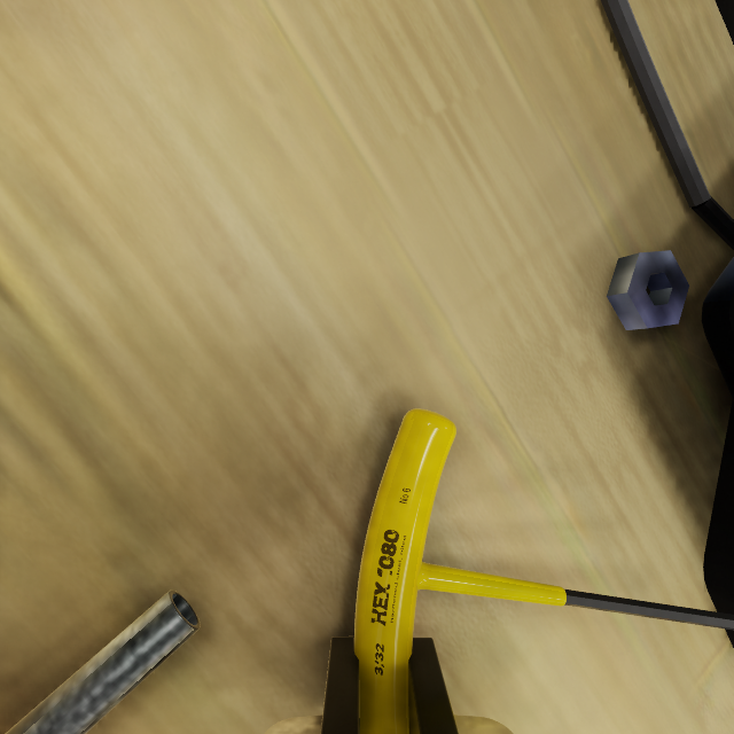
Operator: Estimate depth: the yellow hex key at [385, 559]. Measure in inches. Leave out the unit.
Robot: 4.3
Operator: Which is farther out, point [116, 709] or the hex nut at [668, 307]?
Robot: hex nut at [668, 307]
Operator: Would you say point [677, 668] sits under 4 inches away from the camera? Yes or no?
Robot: no
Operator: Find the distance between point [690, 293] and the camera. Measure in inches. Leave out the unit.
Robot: 6.6
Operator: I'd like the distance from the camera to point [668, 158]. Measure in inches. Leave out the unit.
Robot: 6.4
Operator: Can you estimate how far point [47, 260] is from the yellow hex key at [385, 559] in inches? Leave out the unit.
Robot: 4.0
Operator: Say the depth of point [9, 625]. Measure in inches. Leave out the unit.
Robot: 3.9
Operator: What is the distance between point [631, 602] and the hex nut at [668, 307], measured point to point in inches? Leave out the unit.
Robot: 3.6
